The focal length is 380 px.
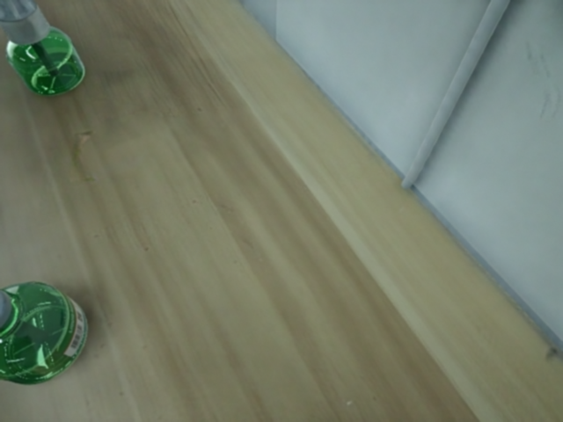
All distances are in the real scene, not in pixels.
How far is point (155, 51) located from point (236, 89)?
8.3 centimetres

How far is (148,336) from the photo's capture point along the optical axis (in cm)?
20.4

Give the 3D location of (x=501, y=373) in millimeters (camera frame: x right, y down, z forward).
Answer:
(114, 84, 197)

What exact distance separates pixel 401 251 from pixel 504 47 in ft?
0.392

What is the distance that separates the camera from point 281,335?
0.205 metres

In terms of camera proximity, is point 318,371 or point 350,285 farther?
point 350,285

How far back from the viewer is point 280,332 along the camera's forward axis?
206 millimetres

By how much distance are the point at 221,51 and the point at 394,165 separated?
0.175m

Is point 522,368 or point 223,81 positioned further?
point 223,81

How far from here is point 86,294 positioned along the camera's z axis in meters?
0.215

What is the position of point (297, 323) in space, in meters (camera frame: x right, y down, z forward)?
(0.009, 0.062, 0.209)

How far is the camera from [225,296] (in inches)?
8.49

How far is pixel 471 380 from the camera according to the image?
0.195 m

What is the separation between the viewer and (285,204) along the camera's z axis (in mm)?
247

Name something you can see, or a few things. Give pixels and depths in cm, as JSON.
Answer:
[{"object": "power strip cable", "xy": [482, 39], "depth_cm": 15.6}, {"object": "green liquid bottle", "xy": [47, 73], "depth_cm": 27.5}]

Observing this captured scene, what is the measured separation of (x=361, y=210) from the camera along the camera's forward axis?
245 millimetres

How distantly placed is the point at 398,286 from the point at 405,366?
0.043 m

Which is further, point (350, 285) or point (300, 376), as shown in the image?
point (350, 285)
